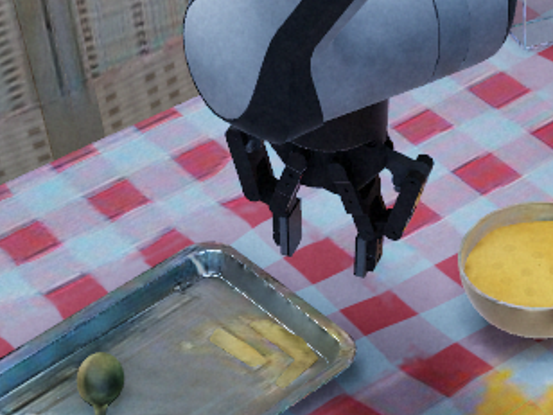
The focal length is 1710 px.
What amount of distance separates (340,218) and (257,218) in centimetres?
6.6

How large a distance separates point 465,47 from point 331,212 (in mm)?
466

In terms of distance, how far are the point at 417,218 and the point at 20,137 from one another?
0.497 metres

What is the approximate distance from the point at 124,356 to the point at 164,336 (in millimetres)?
33

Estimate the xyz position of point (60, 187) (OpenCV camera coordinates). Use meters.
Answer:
(-0.177, -0.016, 1.410)

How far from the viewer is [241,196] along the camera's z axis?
4.521ft

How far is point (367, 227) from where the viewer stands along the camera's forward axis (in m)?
1.109

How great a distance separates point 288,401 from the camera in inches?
46.09

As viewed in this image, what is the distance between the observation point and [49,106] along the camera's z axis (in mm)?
1663

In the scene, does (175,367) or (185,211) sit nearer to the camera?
(175,367)

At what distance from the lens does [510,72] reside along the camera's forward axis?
147.6 centimetres

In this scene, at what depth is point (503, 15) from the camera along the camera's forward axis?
89.7cm

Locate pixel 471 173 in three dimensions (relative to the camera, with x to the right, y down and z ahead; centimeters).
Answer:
(15.7, -2.7, 137.3)

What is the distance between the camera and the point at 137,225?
1.362 m

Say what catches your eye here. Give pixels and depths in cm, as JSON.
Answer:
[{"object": "silver metal tray", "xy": [239, 353], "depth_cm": 123.4}, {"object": "dark spoon", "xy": [110, 381], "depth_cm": 121.7}]

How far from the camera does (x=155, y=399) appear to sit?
1206mm
